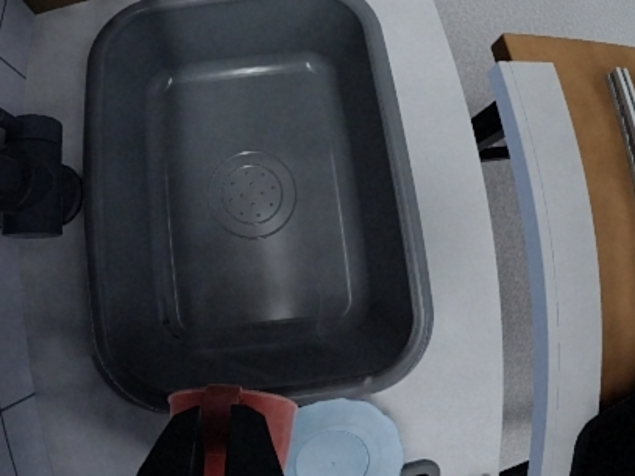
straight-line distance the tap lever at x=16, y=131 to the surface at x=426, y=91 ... 22.3 cm
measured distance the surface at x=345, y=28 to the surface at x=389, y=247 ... 14.0 cm
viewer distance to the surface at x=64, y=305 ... 18.3 cm
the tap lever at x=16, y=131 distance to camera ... 14.1 cm
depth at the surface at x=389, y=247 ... 22.3 cm
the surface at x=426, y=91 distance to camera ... 21.5 cm
